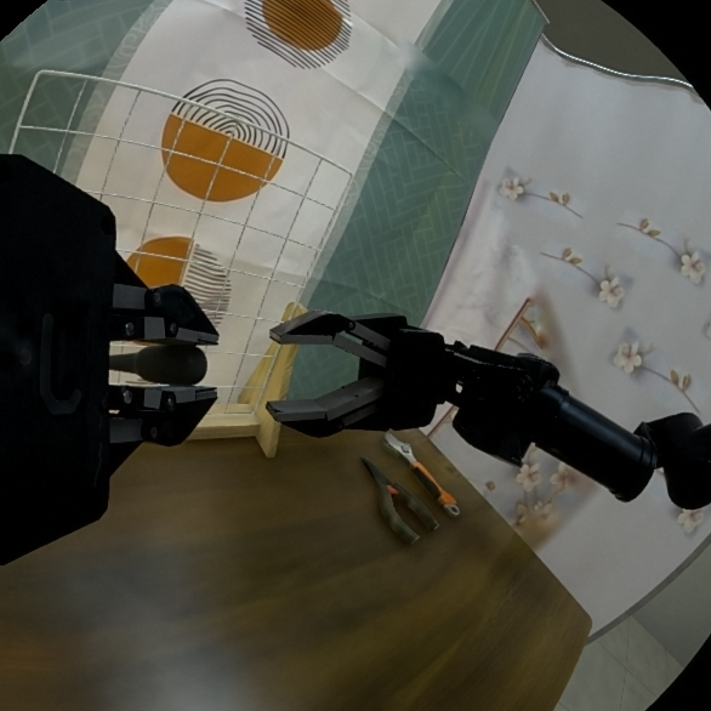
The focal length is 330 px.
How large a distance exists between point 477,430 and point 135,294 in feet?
1.096

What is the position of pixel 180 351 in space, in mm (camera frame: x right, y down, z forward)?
(-83, -3, 142)

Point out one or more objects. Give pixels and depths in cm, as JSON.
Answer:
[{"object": "dark grey screwdriver", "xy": [186, 360], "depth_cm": 14.1}]

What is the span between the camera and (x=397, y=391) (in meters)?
0.246

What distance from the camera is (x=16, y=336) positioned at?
4.0 cm

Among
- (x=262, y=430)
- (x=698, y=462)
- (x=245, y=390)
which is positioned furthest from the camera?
(x=245, y=390)

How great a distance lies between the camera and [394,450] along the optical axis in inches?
22.40

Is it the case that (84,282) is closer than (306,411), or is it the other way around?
(84,282)

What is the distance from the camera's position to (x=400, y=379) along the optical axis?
0.805 ft

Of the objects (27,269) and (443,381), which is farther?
(443,381)

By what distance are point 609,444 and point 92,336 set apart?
428mm

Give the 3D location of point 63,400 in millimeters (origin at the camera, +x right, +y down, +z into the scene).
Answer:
(-63, 8, 52)

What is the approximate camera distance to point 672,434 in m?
0.268

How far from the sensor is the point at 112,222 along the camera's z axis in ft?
0.214

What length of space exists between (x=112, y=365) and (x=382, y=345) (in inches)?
7.35

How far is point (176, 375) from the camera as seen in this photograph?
0.462 feet

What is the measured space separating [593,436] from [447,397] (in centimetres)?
19.4

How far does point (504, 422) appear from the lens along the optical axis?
0.318 m
